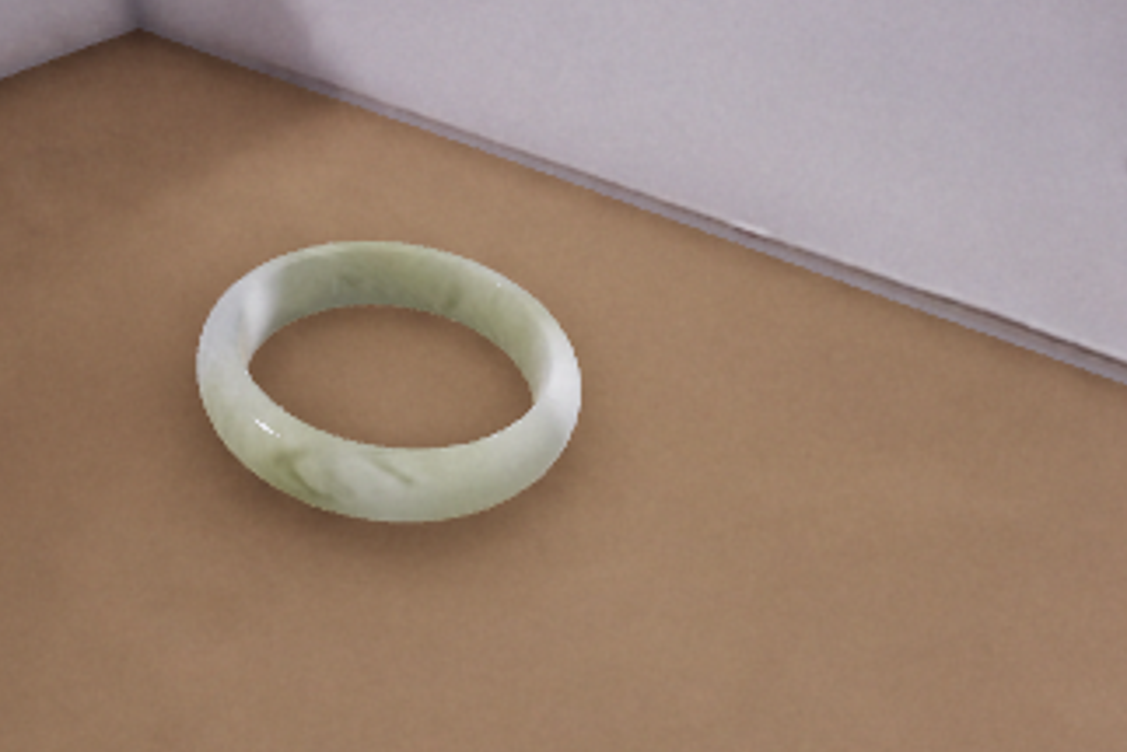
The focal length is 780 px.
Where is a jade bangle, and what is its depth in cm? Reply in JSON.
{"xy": [271, 302], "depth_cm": 17.1}
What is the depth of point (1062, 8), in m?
0.18
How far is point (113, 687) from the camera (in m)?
0.12
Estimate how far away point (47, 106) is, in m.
0.23
